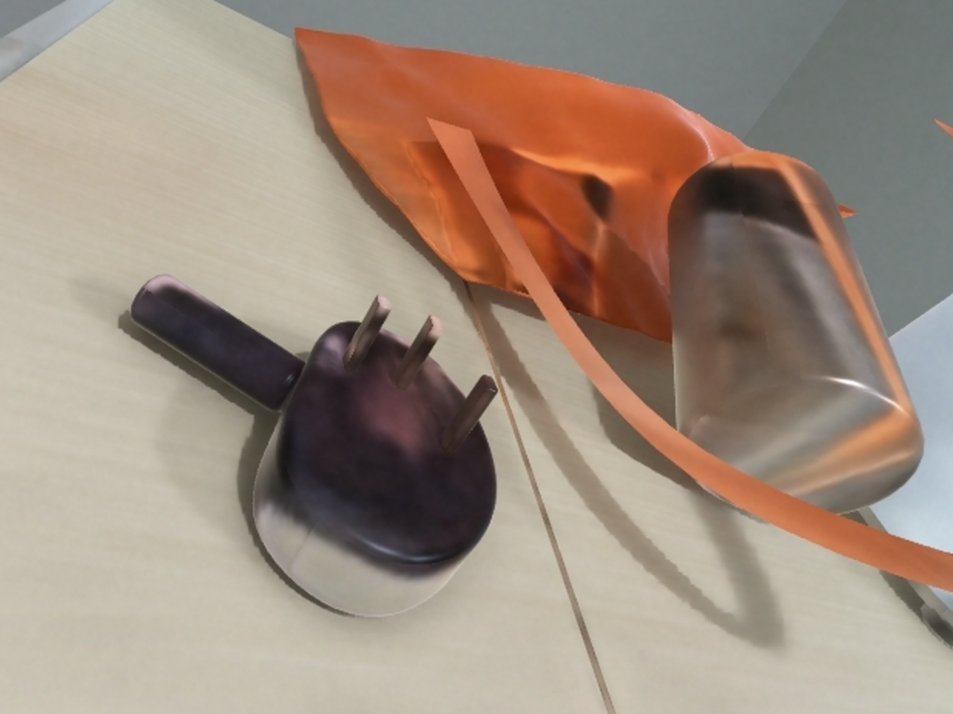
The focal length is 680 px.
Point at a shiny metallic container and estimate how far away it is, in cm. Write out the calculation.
Position in the image: (747, 244)
Opposite edges: (674, 378), (874, 301)
Apparent span = sqrt((874 - 674)**2 + (378 - 301)**2) = 214 px
Actual span ~ 6.8 cm
Depth = focal length * actual span / apparent span = 680 * 6.8 / 214 = 21.6 cm
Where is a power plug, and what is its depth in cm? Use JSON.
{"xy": [389, 464], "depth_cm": 12.8}
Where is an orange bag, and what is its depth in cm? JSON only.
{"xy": [529, 181], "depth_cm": 31.9}
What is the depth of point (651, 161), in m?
0.36
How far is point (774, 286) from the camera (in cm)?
21.1
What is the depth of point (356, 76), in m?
0.37
